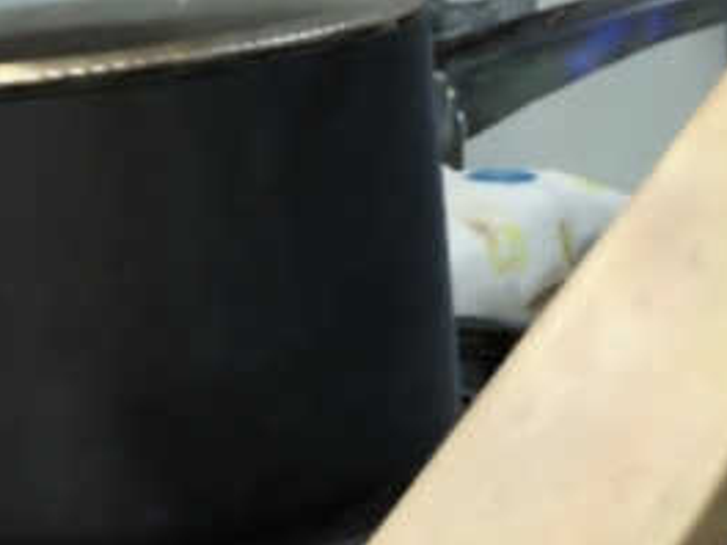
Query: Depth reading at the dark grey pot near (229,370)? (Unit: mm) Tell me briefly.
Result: The z-distance from the camera to the dark grey pot near (229,370) is 453mm.
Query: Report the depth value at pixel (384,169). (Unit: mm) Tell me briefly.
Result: Along the camera's viewing axis, pixel (384,169) is 475mm out.
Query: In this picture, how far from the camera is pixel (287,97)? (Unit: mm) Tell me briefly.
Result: Pixel (287,97) lies at roughly 451mm from the camera.
